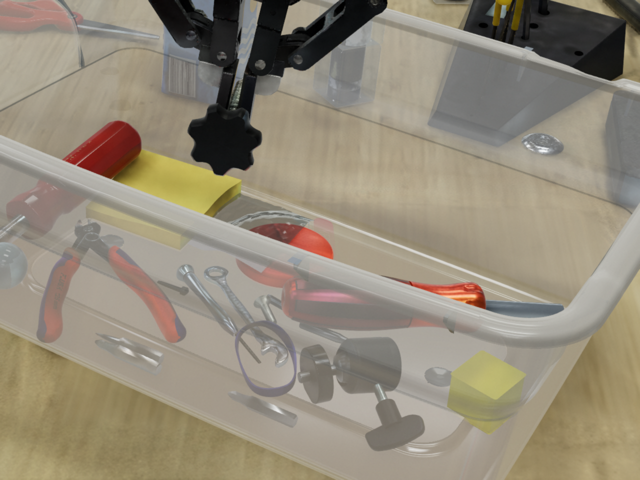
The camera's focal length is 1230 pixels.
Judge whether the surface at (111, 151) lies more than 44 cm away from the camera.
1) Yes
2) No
1) Yes
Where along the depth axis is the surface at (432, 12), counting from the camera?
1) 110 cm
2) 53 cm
1) 110 cm
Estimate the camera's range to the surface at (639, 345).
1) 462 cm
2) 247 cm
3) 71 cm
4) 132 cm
3) 71 cm
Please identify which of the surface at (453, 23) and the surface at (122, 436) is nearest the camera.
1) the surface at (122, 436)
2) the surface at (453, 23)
1) the surface at (122, 436)
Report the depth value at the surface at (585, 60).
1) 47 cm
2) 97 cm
2) 97 cm
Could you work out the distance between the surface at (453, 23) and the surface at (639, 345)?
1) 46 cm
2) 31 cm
1) 46 cm
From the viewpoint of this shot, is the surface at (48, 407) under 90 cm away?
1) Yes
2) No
1) Yes
